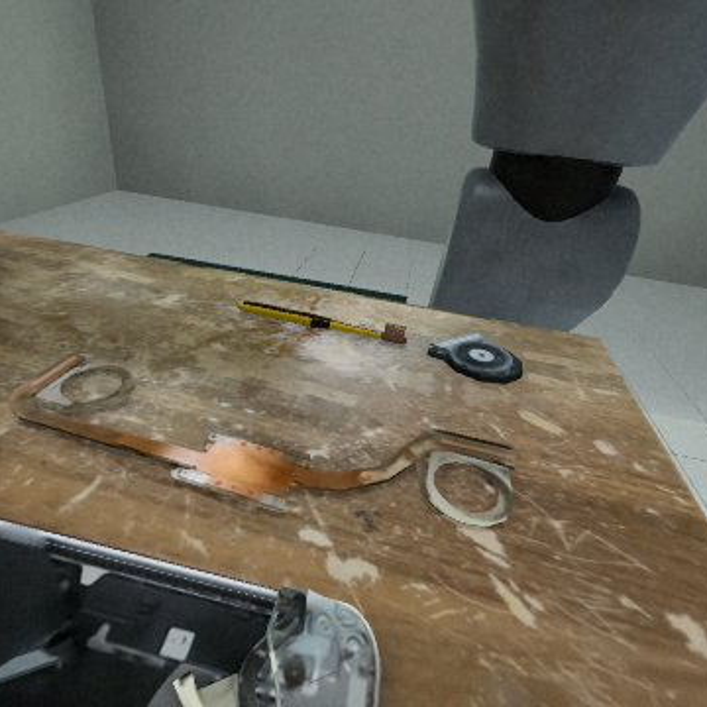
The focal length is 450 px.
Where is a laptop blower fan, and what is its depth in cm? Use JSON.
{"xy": [480, 354], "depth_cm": 32.7}
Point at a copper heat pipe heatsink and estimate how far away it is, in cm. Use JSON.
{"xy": [283, 468], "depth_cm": 22.1}
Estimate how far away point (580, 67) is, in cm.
36.2
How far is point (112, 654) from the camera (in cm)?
14.0
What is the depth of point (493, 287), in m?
0.481
